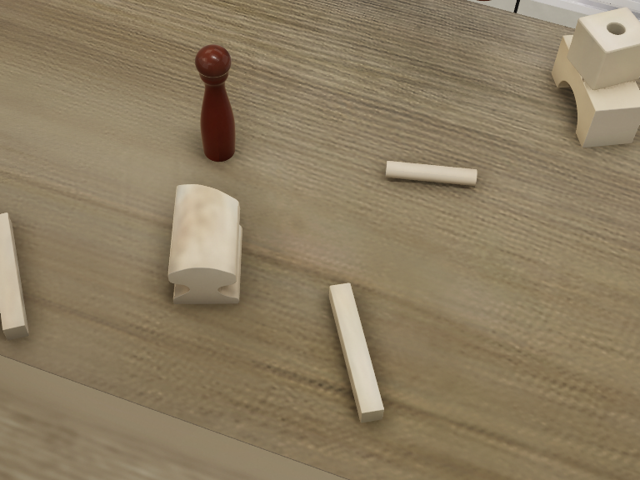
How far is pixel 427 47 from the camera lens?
0.588 m

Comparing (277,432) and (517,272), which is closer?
(277,432)

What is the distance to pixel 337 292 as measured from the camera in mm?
467

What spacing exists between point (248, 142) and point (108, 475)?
0.286m

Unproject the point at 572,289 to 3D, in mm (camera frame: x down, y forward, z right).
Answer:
(25, 485, 126)

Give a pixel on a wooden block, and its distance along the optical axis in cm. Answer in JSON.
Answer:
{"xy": [619, 117], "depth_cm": 52.6}

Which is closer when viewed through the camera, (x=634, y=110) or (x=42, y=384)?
(x=42, y=384)

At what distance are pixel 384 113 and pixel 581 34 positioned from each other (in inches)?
4.50

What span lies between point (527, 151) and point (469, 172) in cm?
4.4

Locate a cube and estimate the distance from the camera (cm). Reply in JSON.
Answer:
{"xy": [613, 57], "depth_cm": 51.1}

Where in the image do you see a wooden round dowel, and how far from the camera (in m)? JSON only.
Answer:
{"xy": [426, 170], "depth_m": 0.518}

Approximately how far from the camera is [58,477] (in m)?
0.278

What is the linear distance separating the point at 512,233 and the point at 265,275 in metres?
0.130

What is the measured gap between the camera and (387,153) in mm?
536

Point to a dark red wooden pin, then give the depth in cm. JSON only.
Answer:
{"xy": [216, 96], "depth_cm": 49.2}

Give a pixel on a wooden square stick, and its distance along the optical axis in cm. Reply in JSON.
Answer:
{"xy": [361, 372], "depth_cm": 44.2}

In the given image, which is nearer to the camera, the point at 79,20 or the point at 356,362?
the point at 356,362

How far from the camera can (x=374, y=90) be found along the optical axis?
1.853ft

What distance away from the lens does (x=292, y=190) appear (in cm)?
51.8

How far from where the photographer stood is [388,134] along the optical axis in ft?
1.785

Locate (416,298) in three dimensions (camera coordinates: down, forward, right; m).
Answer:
(0.029, 0.479, 0.047)

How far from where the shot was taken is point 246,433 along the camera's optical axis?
17.03 inches
